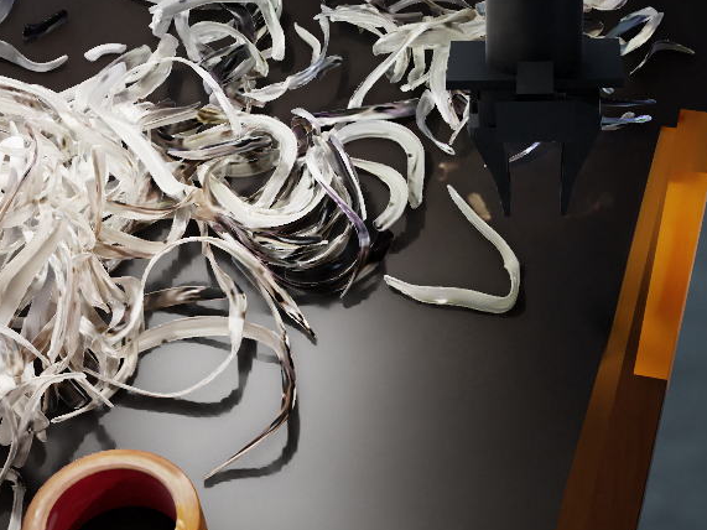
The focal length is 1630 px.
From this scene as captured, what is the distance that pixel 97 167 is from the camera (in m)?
1.018

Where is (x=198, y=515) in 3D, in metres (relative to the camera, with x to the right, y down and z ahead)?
(-0.087, 0.141, 0.918)

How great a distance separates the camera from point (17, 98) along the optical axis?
116.3 centimetres

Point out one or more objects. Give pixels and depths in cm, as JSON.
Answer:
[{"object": "translucent strip", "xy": [447, 294], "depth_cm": 105.2}, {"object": "orange tape roll", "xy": [50, 519], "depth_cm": 93.1}]

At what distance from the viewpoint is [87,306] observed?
105.1 cm

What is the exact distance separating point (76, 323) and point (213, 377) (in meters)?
0.090

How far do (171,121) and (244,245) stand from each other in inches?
5.35

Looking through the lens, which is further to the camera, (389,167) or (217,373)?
(389,167)

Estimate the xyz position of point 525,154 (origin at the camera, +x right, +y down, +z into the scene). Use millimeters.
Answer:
(120, -77, 1137)

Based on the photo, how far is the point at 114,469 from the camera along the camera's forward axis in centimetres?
94.6

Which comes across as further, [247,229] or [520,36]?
[247,229]

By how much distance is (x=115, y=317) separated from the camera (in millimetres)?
1065

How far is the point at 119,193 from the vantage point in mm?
1088

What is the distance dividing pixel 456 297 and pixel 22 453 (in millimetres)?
289

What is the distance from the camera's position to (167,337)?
1.056 meters

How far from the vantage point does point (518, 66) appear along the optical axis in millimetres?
920

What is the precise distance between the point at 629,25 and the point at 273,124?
27.0cm

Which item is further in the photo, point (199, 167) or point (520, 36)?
point (199, 167)
